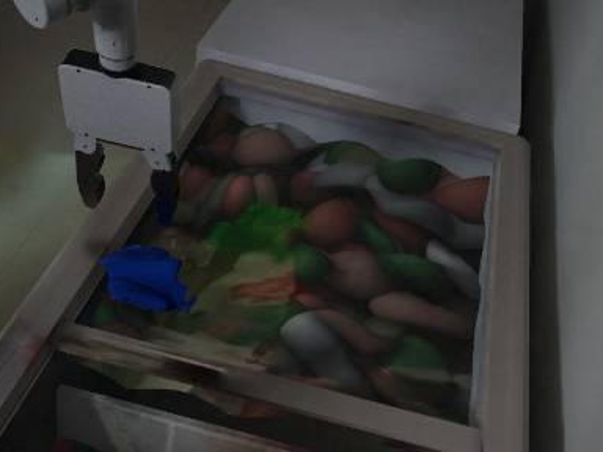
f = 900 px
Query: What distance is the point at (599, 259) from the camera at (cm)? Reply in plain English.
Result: The camera is 142 cm from the point at (599, 259).
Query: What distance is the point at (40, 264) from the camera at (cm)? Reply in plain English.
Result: The camera is 271 cm from the point at (40, 264).
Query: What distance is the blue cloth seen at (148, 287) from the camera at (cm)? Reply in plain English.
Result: The camera is 141 cm from the blue cloth seen at (148, 287).
